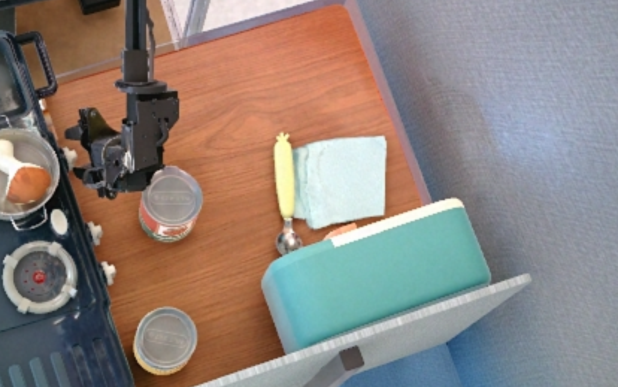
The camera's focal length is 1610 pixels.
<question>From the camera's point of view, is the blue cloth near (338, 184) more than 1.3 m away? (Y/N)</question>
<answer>Y</answer>
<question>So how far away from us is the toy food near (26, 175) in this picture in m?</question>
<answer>1.72 m</answer>
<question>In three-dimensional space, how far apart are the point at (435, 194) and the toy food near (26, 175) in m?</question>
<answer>0.54 m</answer>
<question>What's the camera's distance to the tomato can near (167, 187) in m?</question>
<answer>1.78 m</answer>
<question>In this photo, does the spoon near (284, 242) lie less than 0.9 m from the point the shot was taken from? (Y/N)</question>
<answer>N</answer>
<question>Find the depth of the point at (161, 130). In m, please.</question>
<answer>1.61 m</answer>
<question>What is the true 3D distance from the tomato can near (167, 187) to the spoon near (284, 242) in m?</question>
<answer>0.16 m</answer>
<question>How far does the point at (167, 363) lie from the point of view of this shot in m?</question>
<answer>1.75 m</answer>
